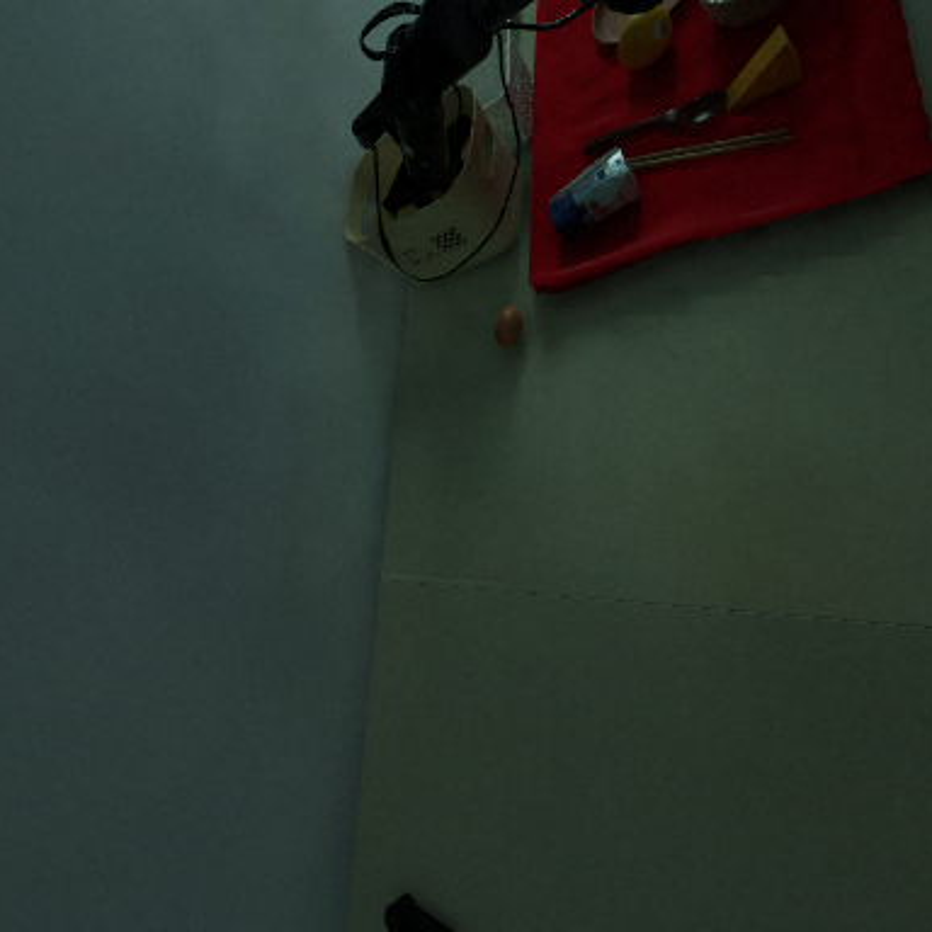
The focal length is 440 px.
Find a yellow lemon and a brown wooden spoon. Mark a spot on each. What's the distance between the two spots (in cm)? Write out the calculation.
Yellow lemon: at (637, 44), depth ≈ 55.5 cm
Brown wooden spoon: at (700, 110), depth ≈ 52.7 cm
Difference in the image plane ≈ 12.4 cm
Depth difference = 55.5 - 52.7 = 2.8 cm
Straight-line distance = √(difference in the image plane² + depth difference²) = √(12.4² + 2.8²) = 12.7 cm
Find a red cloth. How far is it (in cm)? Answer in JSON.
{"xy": [850, 112], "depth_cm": 42.9}
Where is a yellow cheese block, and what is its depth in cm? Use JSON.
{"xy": [748, 86], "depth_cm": 47.8}
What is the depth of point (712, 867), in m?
0.380
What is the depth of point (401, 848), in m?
0.563
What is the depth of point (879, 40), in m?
0.429
